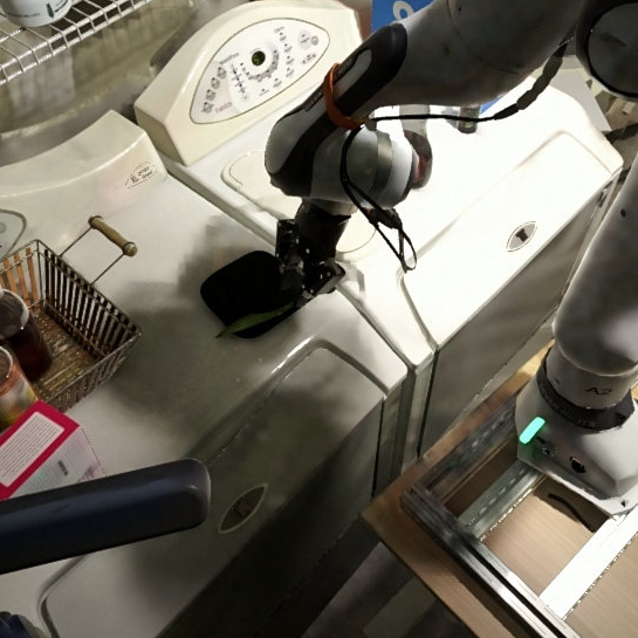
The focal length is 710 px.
depth of point (608,349)
Measure in centimetres. Use a full sentence.
The distance from the camera to point (608,349) is 69.0cm.
Give the 3D distance separating the slatted basket at (132,249) and point (267,396). Measure in centimetres. Use a full sentence.
Measured in 3D, the distance from the slatted basket at (132,249) to point (267,396) is 29.1cm.
how far between the white washer lid at (503,276) and point (41,558)
Measure in centimetres. Use a full sentence.
The Euclidean distance from the white washer lid at (503,276) to point (41,558) measures 99.6cm.
Depth reading at point (41,558) (centimetres)? Use a full sentence.
Point (41,558) is at a depth of 39.3cm.
What distance separates point (389,273) from the camera (centimetres)? Use a full sentence.
The z-distance from the camera to point (389,273) is 116.3cm.
Along the viewing direction, how far away is the slatted basket at (132,249) (centimetres)? Use a full sentence.
The slatted basket at (132,249) lies at roughly 105.3cm from the camera.
What depth does the camera see the white washer lid at (503,276) at (centimetres)? Use a full sentence.
The camera's distance to the white washer lid at (503,276) comes out to 124.4cm.
